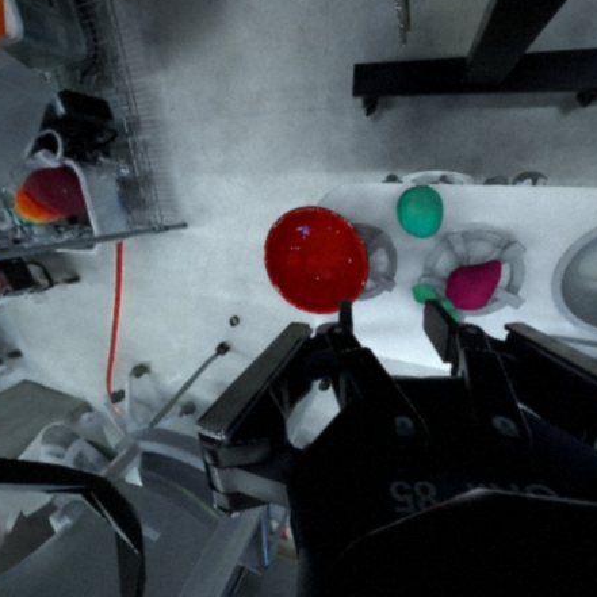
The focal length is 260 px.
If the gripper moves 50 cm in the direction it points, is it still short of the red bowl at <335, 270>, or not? No
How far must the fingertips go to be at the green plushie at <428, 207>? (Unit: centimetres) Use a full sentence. The Euclidean distance from the gripper fingertips to the green plushie at <428, 207> is 20.1 cm.
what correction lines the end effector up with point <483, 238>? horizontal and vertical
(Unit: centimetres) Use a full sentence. The planar move that aligns the end effector with point <483, 238> is 16.4 cm right and 1.3 cm up.
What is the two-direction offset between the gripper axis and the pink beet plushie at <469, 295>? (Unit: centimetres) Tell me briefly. Move 13.2 cm right and 5.1 cm down.
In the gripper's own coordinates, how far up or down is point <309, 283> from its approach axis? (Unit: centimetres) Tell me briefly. It's 7.0 cm down.
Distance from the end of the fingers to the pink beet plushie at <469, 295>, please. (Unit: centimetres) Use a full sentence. The straight-line distance between the gripper tips and the pink beet plushie at <469, 295> is 20.7 cm.
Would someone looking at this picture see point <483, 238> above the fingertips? Yes.
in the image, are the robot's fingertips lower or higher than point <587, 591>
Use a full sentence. The robot's fingertips are higher in the image.
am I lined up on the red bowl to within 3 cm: No
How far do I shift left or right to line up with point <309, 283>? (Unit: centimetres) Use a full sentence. To be in line with point <309, 283>, the fingertips should slide 8.1 cm left.
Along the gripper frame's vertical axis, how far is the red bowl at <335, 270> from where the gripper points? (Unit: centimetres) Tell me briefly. Move the gripper 4.6 cm down.
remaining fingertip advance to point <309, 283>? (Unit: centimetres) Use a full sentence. In the pointing direction, the distance still to close between the jaws and point <309, 283> is 24.2 cm.
